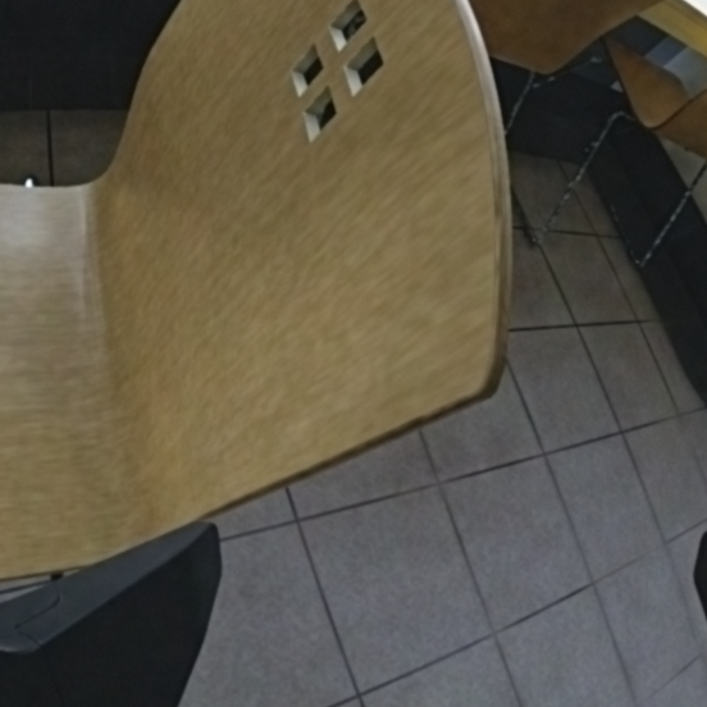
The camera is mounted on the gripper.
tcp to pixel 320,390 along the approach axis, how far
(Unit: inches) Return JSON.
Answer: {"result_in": 7.6}
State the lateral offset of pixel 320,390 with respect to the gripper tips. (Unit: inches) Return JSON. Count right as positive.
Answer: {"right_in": -2.1}
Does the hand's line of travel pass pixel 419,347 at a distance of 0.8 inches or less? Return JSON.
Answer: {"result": true}
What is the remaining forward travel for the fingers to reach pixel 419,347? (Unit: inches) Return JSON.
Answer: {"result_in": 6.2}
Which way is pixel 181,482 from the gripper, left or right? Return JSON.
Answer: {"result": "left"}
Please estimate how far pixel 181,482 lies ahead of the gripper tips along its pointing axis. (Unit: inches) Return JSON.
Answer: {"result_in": 11.2}
